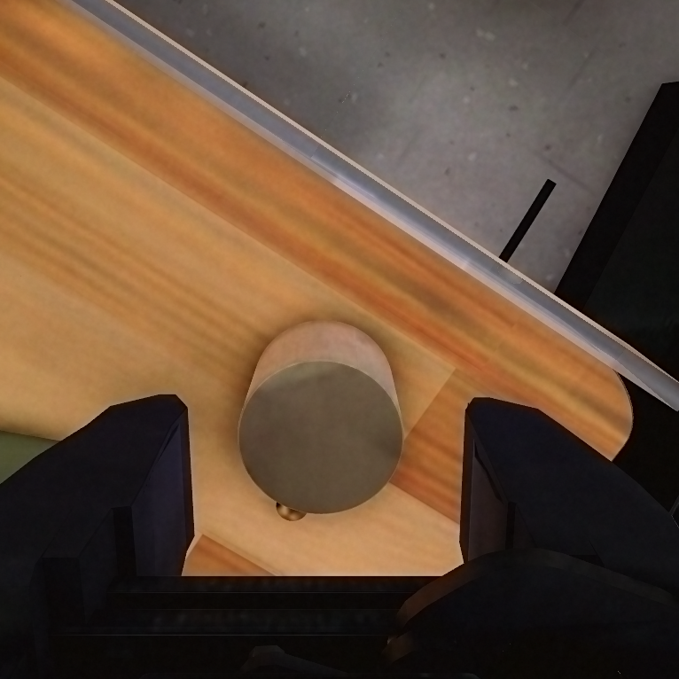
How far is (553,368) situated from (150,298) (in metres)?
0.08

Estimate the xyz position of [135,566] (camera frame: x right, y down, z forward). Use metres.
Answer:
(-0.023, 0.025, 0.090)

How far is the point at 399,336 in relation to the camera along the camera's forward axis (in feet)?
0.54

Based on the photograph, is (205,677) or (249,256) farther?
(249,256)

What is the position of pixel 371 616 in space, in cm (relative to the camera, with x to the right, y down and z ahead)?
(0.3, 2.8, 8.2)

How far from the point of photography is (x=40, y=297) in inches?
6.43

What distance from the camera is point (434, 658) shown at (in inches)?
2.61

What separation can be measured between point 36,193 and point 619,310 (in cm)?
48.7

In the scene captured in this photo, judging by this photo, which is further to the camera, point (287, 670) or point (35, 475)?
point (35, 475)

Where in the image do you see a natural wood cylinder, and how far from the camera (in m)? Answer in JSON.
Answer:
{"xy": [338, 443], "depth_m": 0.140}

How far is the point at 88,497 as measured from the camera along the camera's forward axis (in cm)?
9.0

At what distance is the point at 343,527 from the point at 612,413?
0.06 m

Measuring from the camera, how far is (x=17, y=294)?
16.3 centimetres

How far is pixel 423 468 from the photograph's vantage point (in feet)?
0.57

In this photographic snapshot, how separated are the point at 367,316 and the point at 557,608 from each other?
3.98 inches

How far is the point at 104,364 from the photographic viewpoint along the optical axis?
0.17 meters

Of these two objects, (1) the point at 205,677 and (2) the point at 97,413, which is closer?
(1) the point at 205,677

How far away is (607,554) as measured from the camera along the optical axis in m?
0.08
